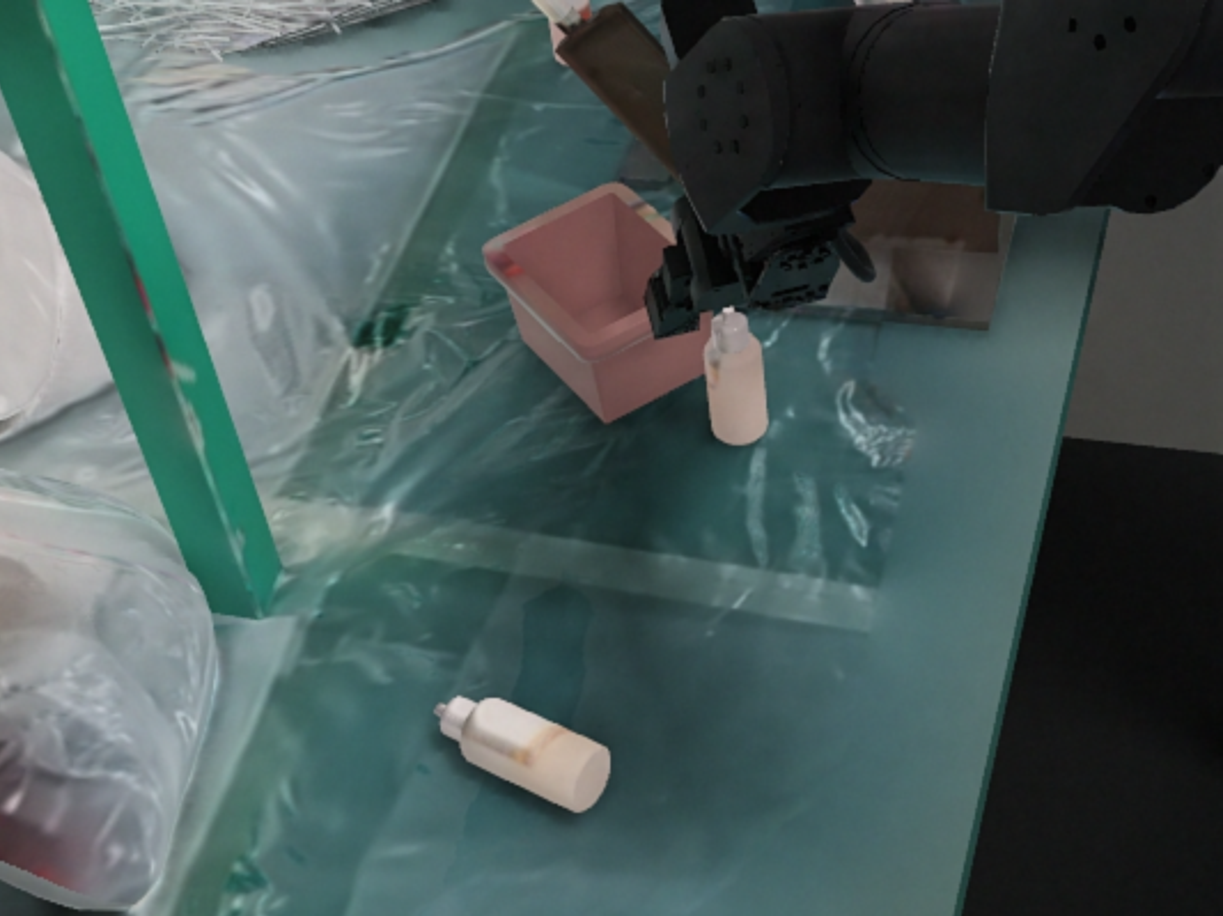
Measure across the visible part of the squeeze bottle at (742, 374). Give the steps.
True span ≈ 3.5 cm
Endpoints: (707, 378), (763, 373)
Span in pixels = √((763 − 707)² + (378 − 373)²) = 56 px
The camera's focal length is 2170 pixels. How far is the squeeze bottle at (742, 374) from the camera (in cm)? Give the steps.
Depth = focal length × true span ÷ span in pixels = 2170 × 3.5 ÷ 56 = 135.6 cm
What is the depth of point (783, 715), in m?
1.209
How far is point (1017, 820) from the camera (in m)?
1.632
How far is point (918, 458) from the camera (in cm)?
133.5
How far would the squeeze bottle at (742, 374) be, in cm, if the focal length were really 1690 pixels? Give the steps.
Depth = focal length × true span ÷ span in pixels = 1690 × 3.5 ÷ 56 = 105.6 cm
